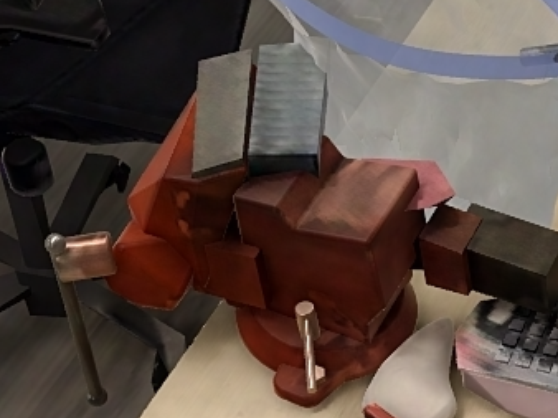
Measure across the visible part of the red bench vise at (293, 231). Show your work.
Physical span: about 26.2 cm
Edges: (224, 54), (351, 379)
Apparent span = sqrt((351 - 224)^2 + (379 - 54)^2) = 349 px
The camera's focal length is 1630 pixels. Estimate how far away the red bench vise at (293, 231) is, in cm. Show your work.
Distance = focal length * physical span / apparent span = 1630 * 26.2 / 349 = 122.4 cm
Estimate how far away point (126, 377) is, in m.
2.445
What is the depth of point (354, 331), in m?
1.226
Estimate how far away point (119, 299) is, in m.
2.347
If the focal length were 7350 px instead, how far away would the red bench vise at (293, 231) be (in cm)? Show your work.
Distance = focal length * physical span / apparent span = 7350 * 26.2 / 349 = 551.8 cm
